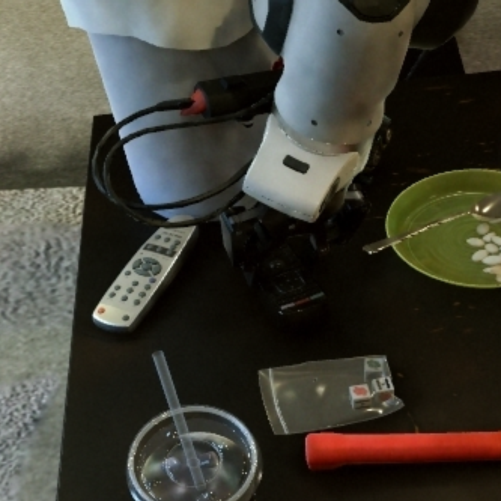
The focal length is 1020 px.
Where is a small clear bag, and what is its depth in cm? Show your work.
Pixel: (367, 391)
Opposite edges: (264, 404), (390, 382)
Size in pixels = sqrt((390 - 264)^2 + (404 - 382)^2) = 128 px
Real size ≈ 11.0 cm
Distance = focal length * real size / size in pixels = 1020 * 11.0 / 128 = 87.7 cm
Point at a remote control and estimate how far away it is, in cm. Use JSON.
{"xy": [148, 277], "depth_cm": 101.0}
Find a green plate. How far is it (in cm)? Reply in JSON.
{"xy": [432, 253], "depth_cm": 101.9}
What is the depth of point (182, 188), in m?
1.06
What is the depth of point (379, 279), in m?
1.00
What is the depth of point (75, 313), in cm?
101.2
